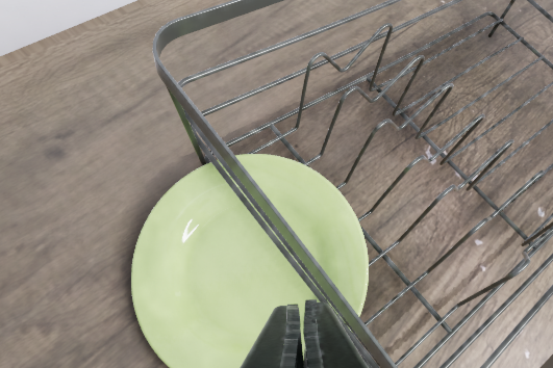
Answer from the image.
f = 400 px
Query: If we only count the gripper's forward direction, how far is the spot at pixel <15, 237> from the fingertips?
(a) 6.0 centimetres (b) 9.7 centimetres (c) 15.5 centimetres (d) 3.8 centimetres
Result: c
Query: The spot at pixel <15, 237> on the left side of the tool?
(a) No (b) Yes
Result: b
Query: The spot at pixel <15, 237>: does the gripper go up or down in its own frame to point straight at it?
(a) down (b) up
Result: a
